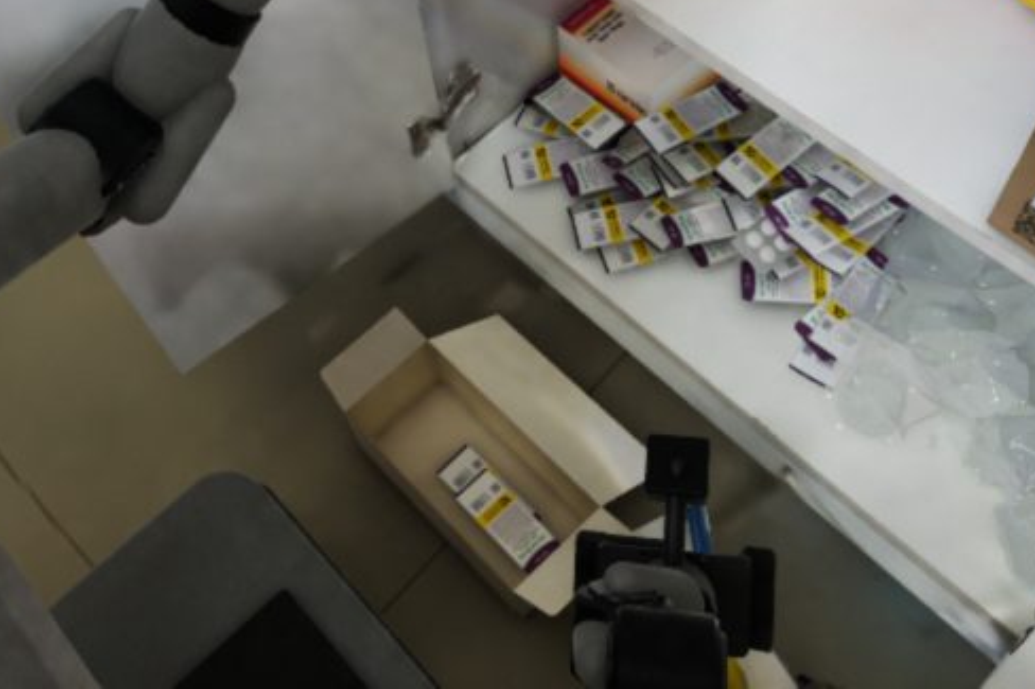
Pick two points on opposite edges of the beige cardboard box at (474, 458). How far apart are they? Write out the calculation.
True size ≈ 19.2 cm
Edge pixels: (420, 509), (564, 375)
Apparent size = √((564 − 420)² + (509 − 375)²) = 197 px
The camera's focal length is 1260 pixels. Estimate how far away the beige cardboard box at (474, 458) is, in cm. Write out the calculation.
Depth = focal length × true size ÷ apparent size = 1260 × 19.2 ÷ 197 = 122.8 cm
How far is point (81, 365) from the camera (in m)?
1.344
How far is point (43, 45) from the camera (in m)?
0.831
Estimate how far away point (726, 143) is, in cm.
114.5
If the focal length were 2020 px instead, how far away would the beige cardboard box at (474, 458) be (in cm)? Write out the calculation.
Depth = focal length × true size ÷ apparent size = 2020 × 19.2 ÷ 197 = 196.9 cm
